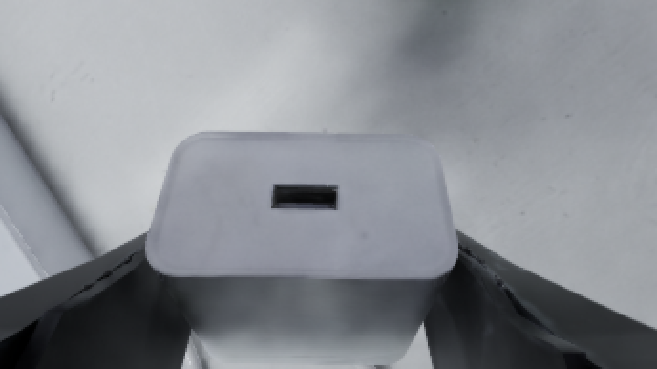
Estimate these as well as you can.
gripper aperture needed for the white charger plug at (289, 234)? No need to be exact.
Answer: 5 centimetres
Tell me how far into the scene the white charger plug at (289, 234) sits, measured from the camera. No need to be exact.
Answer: 8 centimetres
